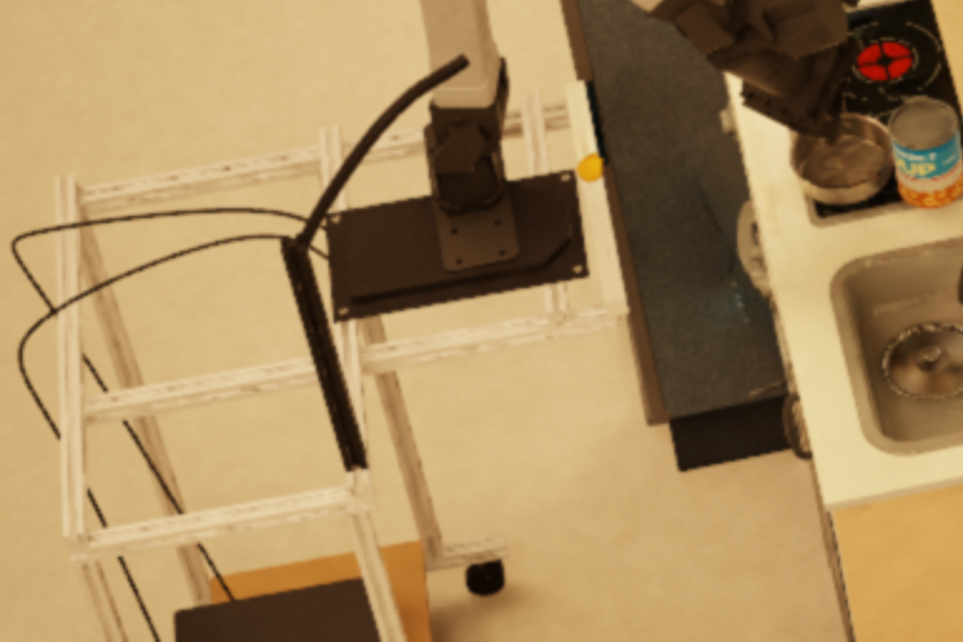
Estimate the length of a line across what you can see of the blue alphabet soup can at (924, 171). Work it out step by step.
Physical span ≈ 5.9 cm
Endpoints: (898, 175), (962, 166)
Span in the image = √((962 - 898)² + (175 - 166)²) = 65 px
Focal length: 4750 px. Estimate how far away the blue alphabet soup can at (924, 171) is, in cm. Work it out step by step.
Depth = focal length · physical span / span in the image = 4750 · 5.9 / 65 = 431.2 cm
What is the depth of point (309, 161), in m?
4.520
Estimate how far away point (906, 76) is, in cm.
447.7
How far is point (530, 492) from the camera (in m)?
5.089
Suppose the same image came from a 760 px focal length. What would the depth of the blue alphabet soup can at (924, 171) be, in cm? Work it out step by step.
Depth = focal length · physical span / span in the image = 760 · 5.9 / 65 = 69.0 cm
